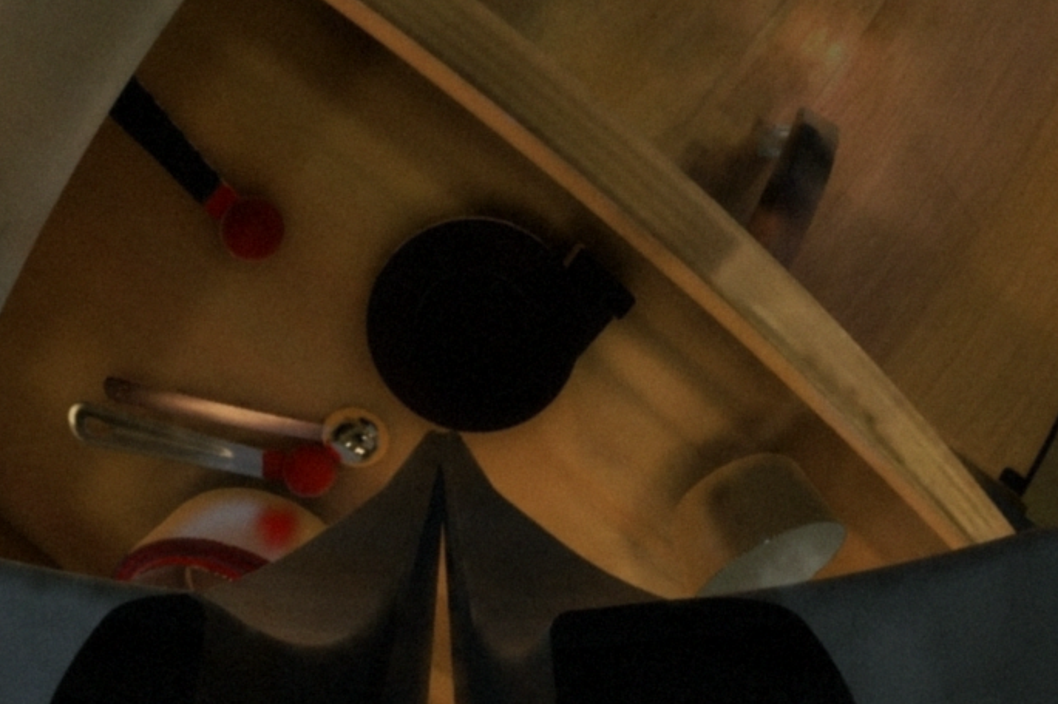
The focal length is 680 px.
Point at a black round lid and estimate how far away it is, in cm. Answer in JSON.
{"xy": [501, 323], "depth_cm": 19.4}
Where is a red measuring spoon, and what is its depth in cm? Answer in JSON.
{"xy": [312, 476], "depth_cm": 20.4}
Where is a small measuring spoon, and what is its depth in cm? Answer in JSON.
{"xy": [362, 439], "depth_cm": 20.5}
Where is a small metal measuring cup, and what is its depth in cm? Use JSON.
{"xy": [722, 550], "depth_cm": 17.0}
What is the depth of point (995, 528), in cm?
12.3
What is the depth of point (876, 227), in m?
0.945
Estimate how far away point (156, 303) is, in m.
0.207
